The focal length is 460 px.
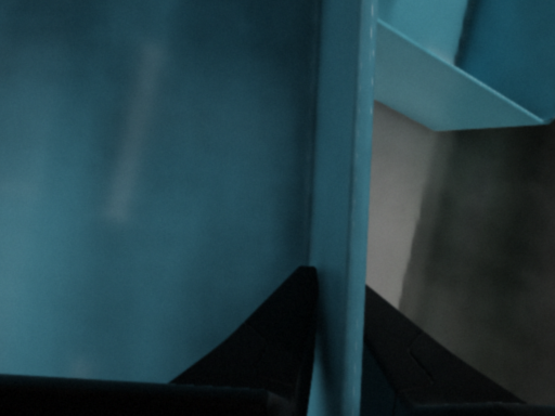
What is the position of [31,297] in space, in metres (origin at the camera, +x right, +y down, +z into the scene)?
(-0.084, 0.030, 0.159)

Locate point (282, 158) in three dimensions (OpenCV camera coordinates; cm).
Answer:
(0.2, -1.6, 15.1)

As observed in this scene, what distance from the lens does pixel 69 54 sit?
158 millimetres

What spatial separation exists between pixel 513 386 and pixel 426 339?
1.345 ft

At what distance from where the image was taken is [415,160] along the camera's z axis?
1.186 feet

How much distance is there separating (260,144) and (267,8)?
0.150 feet

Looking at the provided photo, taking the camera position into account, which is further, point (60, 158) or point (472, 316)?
point (472, 316)

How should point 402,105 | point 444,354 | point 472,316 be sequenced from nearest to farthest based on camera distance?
point 444,354
point 402,105
point 472,316

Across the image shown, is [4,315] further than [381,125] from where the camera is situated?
No

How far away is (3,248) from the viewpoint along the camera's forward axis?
16.0 cm

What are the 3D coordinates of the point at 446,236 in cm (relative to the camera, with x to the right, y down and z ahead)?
(13.7, 2.3, 37.6)

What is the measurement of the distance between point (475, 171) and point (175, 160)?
0.31 m

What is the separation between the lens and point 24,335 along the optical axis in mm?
159

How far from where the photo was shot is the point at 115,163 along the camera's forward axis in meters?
0.16

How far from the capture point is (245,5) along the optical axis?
0.499ft

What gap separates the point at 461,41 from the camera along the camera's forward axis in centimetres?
37.6

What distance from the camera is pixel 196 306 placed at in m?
0.15

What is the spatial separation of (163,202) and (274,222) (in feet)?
0.12

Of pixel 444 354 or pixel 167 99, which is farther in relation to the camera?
pixel 167 99

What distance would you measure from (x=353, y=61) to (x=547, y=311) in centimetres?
45.6

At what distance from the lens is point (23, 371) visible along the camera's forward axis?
0.16 metres

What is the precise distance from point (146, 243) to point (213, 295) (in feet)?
0.09

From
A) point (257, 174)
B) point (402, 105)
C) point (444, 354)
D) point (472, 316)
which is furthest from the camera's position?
point (472, 316)
